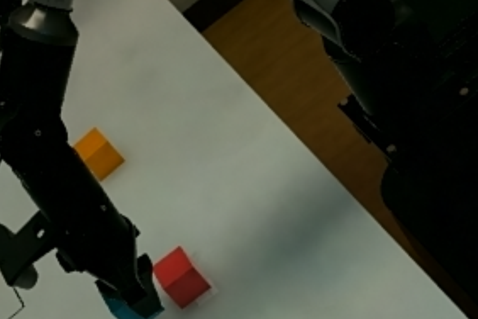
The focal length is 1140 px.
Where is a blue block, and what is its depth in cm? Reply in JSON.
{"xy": [131, 318], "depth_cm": 112.4}
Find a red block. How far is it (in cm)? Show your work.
Pixel: (170, 268)
Edges: (164, 256), (196, 298)
Size in the image = √((196 − 164)² + (298 − 256)²) = 53 px
Actual size ≈ 5.6 cm
Distance from the camera = focal length × actual size ÷ size in the image = 1140 × 5.6 ÷ 53 = 120.5 cm
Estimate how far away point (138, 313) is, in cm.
111.3
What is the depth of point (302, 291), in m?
1.161
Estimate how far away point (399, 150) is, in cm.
116.0
